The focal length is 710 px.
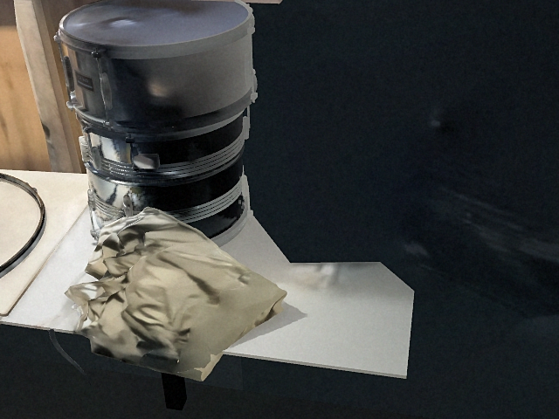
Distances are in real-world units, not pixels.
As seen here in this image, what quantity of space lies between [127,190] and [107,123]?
0.524 feet

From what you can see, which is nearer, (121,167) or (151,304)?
(151,304)

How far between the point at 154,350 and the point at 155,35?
58.3 cm

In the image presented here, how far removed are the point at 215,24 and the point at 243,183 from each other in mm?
367

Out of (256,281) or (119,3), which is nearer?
(256,281)

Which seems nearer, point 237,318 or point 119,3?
point 237,318

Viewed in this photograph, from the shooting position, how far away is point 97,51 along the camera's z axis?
50.26 inches

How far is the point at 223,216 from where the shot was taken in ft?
5.047

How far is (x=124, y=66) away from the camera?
1.293 meters

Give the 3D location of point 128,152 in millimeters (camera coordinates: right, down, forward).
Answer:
(-298, -113, 1405)

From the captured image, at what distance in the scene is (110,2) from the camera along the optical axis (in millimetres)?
1536

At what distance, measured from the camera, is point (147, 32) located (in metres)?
1.345

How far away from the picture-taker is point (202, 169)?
144.8cm

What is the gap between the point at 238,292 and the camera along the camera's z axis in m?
1.323

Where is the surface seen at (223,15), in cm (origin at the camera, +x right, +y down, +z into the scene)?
(-11.4, -39.2, 143.1)

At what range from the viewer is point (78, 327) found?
133.3 centimetres

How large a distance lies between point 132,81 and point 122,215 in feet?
1.011
